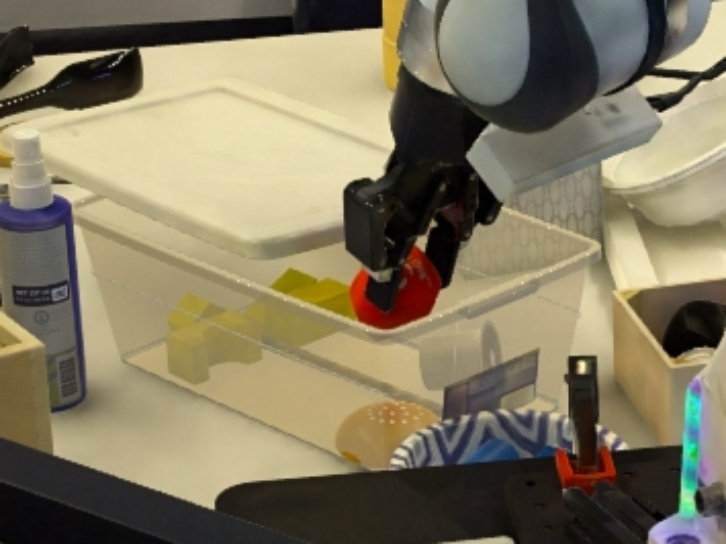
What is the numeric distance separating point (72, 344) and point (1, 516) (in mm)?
1271

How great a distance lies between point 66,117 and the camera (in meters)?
2.294

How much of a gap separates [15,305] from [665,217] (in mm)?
502

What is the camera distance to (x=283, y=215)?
6.840ft

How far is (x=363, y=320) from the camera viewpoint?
2.030m

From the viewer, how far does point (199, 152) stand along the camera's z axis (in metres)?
2.219

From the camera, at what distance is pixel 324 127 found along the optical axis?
88.88 inches

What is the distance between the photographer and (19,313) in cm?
209.5

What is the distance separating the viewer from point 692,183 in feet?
7.487

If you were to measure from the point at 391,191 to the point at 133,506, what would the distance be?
1.133 meters

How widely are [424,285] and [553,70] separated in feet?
1.068

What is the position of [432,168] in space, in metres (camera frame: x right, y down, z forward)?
(0.042, -0.063, 1.952)

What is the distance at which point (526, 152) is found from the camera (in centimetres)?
186.3

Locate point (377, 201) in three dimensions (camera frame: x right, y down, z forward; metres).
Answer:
(0.009, -0.043, 1.932)
